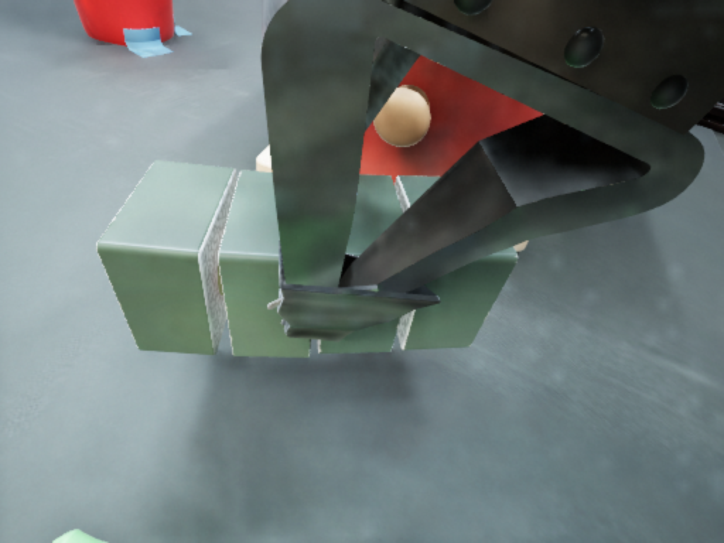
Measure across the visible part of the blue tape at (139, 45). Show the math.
Physical span ≈ 2.1 cm
Edges: (147, 28), (149, 56)
Span in the image = sqrt((149 - 147)^2 + (56 - 28)^2) = 28 px
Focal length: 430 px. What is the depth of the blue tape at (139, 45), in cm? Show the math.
Depth = focal length * physical span / span in the image = 430 * 2.1 / 28 = 32.2 cm
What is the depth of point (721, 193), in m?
0.307
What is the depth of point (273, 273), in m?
0.096
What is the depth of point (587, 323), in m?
0.190
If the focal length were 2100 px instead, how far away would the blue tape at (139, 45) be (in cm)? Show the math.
Depth = focal length * physical span / span in the image = 2100 * 2.1 / 28 = 157.5 cm
